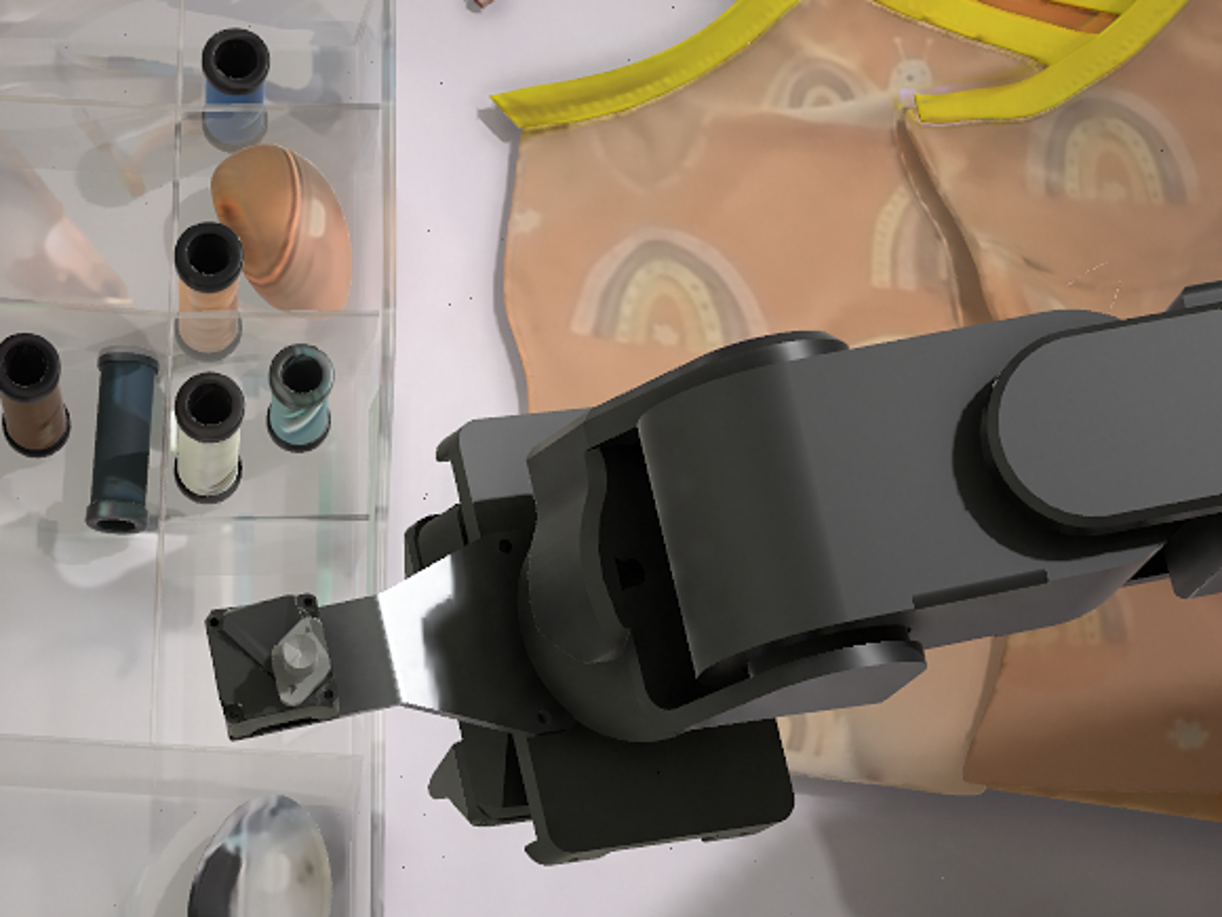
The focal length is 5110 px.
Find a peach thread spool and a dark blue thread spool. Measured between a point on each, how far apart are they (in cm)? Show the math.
Peach thread spool: at (209, 270), depth ~ 137.7 cm
Dark blue thread spool: at (121, 450), depth ~ 138.0 cm
Difference in the image plane ~ 5.4 cm
Depth difference = 138.0 - 137.7 = 0.3 cm
Total distance = sqrt(difference in the image plane**2 + depth difference**2) = sqrt(5.4**2 + 0.3**2) = 5.4 cm
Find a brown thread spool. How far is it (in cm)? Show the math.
Position in the image: (20, 380)
Edge pixels: (1, 400), (60, 390)
Size in pixels = sqrt((60 - 1)**2 + (400 - 390)**2) = 60 px
Actual size ~ 1.6 cm
Depth = focal length * actual size / size in pixels = 5110 * 1.6 / 60 = 136.3 cm
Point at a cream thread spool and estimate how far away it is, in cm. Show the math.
Position in the image: (209, 456)
Edge pixels: (179, 436), (240, 438)
Size in pixels = sqrt((240 - 179)**2 + (438 - 436)**2) = 61 px
Actual size ~ 1.6 cm
Depth = focal length * actual size / size in pixels = 5110 * 1.6 / 61 = 134.0 cm
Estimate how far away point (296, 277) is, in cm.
139.5
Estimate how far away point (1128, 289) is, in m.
1.420
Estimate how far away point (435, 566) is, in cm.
114.4
